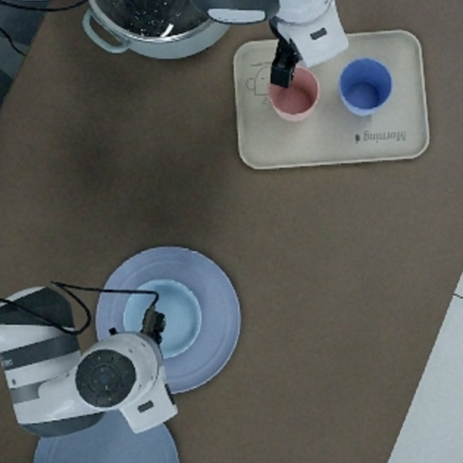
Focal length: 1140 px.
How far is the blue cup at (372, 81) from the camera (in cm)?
181.6
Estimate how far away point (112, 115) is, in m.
1.869
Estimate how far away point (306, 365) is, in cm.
178.2
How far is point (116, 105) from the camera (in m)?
1.871
